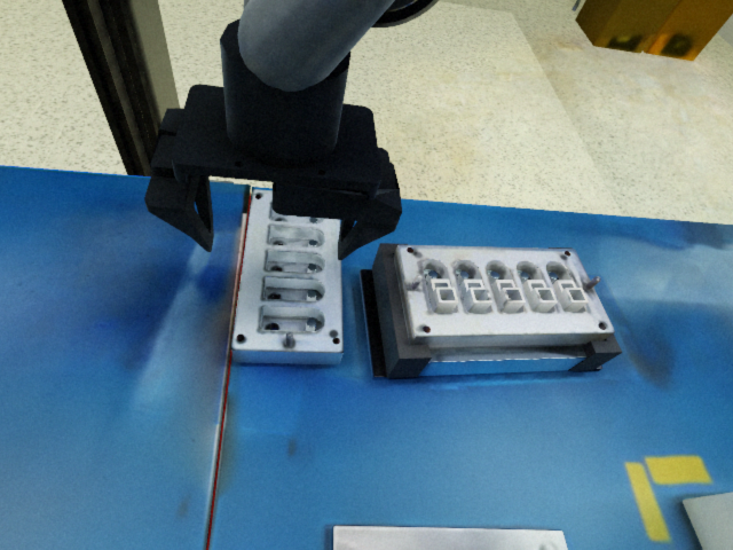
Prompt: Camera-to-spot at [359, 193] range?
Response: 215 millimetres

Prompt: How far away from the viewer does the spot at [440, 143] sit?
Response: 1957 millimetres

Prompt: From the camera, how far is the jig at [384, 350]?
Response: 327 millimetres

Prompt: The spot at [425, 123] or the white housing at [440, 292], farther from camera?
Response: The spot at [425, 123]

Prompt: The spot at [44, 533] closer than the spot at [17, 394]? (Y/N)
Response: Y

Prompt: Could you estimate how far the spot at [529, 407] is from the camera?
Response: 334 millimetres

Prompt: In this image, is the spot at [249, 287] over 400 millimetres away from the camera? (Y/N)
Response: N

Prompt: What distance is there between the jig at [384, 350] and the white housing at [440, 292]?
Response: 64 millimetres

